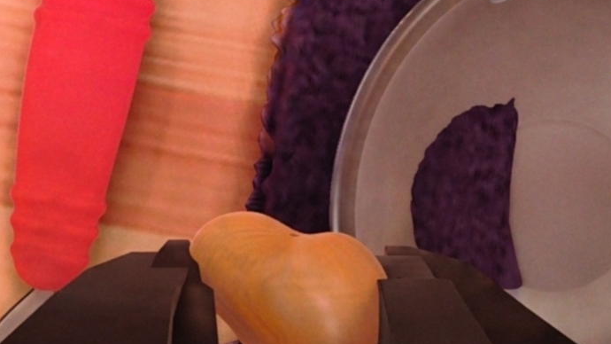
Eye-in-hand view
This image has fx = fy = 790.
Measured from the camera, the spoon at (58, 226) is 0.150 m away.
In the photo, the spoon at (58, 226) is found to the left of the gripper.
